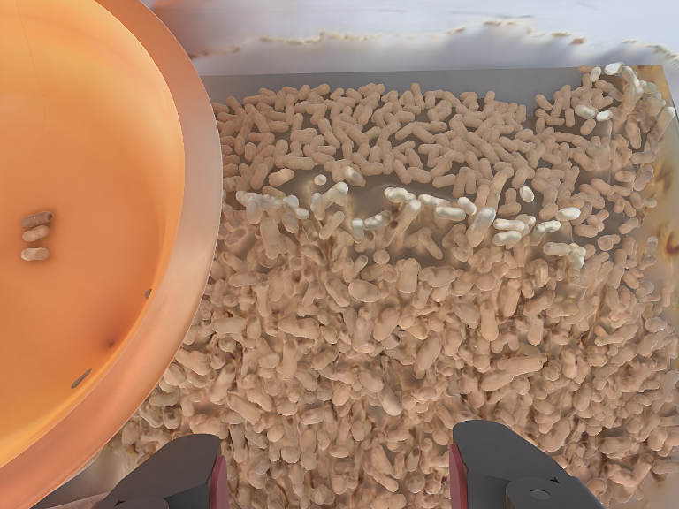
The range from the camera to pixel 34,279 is 495 mm.
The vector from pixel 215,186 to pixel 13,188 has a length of 316 mm.
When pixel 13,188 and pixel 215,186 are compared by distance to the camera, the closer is pixel 215,186.
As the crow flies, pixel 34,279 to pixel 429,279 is 412 mm.
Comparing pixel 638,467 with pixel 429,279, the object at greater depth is pixel 638,467.
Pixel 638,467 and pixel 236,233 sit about 508 mm from each other.
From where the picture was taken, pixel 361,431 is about 462 mm away.
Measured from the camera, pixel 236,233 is 431 mm away.
